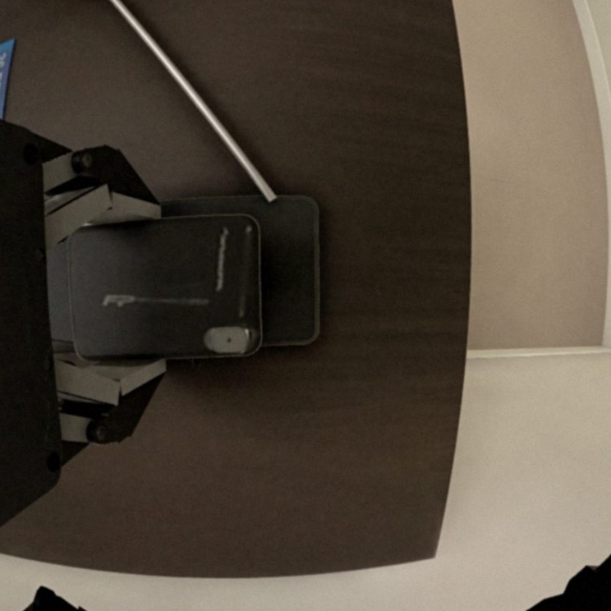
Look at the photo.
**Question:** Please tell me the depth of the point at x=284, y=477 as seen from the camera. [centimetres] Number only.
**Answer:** 19.9

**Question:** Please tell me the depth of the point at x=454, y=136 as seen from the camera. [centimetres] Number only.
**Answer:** 19.6

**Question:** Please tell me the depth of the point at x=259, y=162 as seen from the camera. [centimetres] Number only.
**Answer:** 18.3

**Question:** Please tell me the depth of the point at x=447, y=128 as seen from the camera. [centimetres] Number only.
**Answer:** 19.5

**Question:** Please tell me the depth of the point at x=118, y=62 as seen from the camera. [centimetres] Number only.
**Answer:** 16.7

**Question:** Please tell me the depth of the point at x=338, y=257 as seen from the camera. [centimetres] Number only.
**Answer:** 19.3

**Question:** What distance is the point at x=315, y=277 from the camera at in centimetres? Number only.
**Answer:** 18.3

